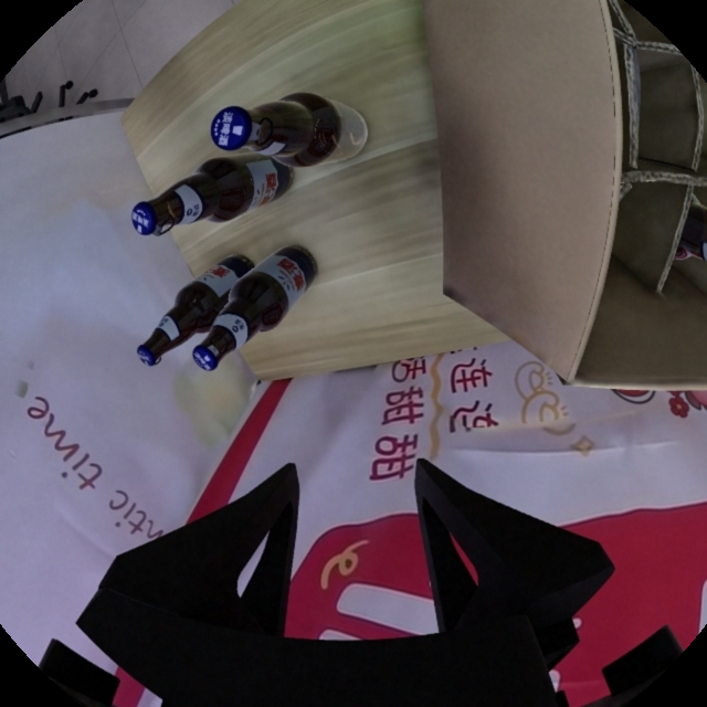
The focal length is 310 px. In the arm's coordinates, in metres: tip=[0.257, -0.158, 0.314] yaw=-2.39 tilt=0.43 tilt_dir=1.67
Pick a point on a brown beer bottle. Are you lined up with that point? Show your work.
Brown beer bottle: at (256, 289)
Where the gripper would land: (419, 232)
Offset right in the image ≈ -0.159 m
Offset up in the image ≈ -0.031 m
Image right, in the arm's axes = (cos(yaw), sin(yaw)) = (cos(-2.39), sin(-2.39)) = (-0.731, -0.683)
Image up, in the arm's axes = (-sin(yaw), cos(yaw)) = (0.683, -0.731)
Move = offset right × image right + offset up × image up = -0.159 × (-0.731, -0.683) + (-0.031) × (0.683, -0.731) = (0.095, 0.131) m
Goal = tip + move = (0.257, -0.158) + (0.095, 0.131) = (0.352, -0.027) m
Length of the move = √(0.095² + 0.131²) = 0.162 m
Lined up (within 0.02 m)? 0.162 ≥ 0.02, so no
